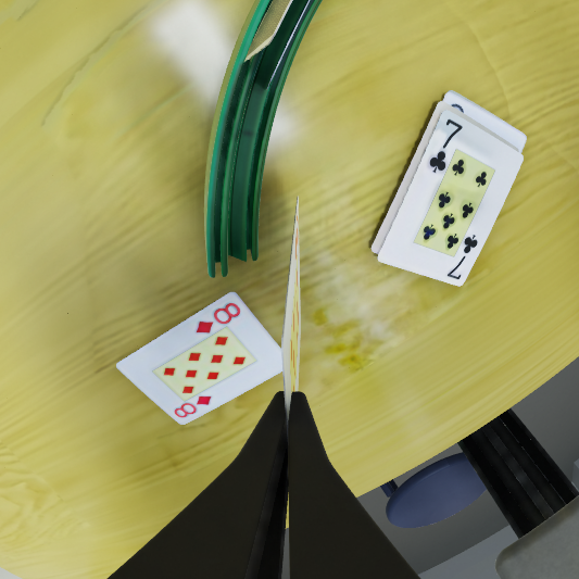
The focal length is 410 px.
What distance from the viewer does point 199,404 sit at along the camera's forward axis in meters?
0.247

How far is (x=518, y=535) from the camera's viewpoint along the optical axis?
1.379 ft

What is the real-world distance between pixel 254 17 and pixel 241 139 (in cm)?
5.3

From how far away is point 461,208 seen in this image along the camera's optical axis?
20.6cm

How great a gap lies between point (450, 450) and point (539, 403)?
485 mm

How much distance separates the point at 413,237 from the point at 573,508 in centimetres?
35.6

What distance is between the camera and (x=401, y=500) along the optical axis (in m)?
0.882

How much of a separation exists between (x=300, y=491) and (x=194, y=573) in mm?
24

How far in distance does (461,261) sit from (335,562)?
205 millimetres

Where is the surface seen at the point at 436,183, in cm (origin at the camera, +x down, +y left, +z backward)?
(-5.4, -7.6, -19.6)

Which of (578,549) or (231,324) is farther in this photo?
(578,549)

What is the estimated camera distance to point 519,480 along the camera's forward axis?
1.521 ft

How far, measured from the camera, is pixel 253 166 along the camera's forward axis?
0.594 ft

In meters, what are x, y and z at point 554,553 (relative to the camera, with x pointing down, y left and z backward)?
(0.272, -0.255, -0.288)

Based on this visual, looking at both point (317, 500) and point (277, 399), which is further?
point (277, 399)

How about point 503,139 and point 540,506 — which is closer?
point 503,139

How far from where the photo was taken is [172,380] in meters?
0.235

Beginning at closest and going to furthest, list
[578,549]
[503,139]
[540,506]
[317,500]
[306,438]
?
1. [317,500]
2. [306,438]
3. [503,139]
4. [578,549]
5. [540,506]

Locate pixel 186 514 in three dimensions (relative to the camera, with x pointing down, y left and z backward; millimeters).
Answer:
(36, 17, -57)

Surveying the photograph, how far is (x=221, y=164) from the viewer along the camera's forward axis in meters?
0.157

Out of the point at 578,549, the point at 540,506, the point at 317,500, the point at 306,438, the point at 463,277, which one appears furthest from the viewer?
the point at 540,506

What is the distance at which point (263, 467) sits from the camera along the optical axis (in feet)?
0.235
